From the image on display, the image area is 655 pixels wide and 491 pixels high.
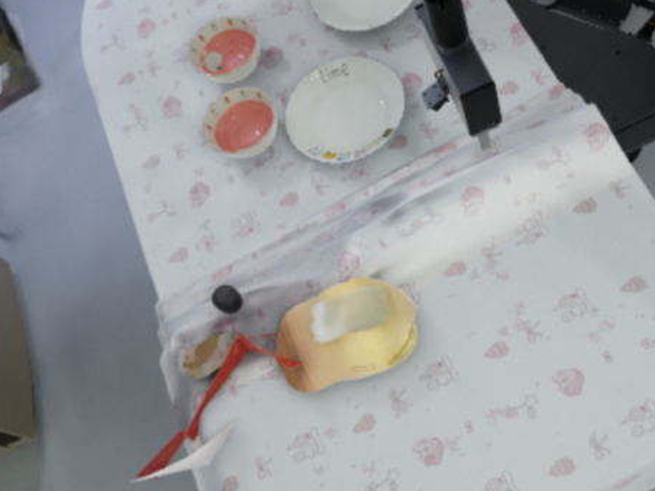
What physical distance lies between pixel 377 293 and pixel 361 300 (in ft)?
0.075

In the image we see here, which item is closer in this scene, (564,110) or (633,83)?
(564,110)

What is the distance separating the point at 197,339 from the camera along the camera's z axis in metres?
1.187

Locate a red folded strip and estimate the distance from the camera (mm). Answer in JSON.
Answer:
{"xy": [225, 368], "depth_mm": 1137}

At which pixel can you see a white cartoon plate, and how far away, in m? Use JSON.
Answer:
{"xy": [344, 122], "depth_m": 1.350}

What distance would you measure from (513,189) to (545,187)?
0.045 meters

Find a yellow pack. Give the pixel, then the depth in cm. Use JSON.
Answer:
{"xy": [332, 365], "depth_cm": 106.6}

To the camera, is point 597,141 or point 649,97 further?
point 649,97

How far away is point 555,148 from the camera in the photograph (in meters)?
1.119

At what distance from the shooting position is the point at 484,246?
110.6 centimetres

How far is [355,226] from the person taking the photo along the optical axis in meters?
1.193

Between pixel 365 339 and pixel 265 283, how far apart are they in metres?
0.226

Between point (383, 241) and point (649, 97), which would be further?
point (649, 97)

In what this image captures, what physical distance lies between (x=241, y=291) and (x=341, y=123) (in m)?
0.333

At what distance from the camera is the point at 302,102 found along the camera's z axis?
137.6 centimetres

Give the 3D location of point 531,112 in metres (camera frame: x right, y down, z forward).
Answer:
(0.312, -0.205, 1.226)

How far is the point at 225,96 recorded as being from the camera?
138.2 centimetres

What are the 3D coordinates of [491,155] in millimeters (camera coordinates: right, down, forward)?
(242, -132, 1180)

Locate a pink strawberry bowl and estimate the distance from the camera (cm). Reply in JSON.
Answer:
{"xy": [244, 110], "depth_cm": 140.3}

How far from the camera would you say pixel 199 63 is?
1451 mm

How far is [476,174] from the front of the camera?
1.145 metres
